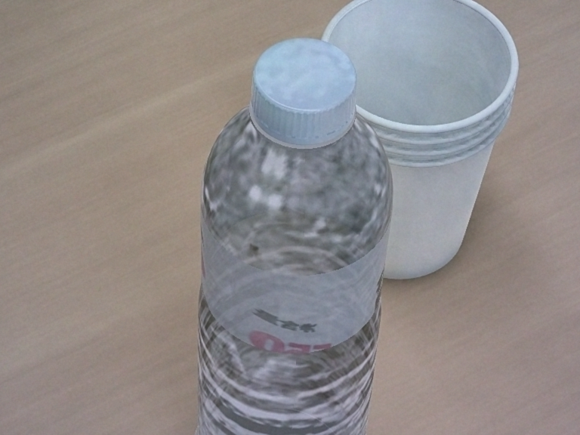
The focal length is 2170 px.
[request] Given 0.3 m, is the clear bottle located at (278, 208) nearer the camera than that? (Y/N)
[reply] N
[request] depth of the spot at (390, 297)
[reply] ~0.862 m
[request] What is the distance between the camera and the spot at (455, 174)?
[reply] ~0.815 m
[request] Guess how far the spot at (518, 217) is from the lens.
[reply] ~0.891 m
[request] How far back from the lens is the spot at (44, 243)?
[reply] ~0.873 m
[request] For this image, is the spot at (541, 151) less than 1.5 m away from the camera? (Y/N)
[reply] Y
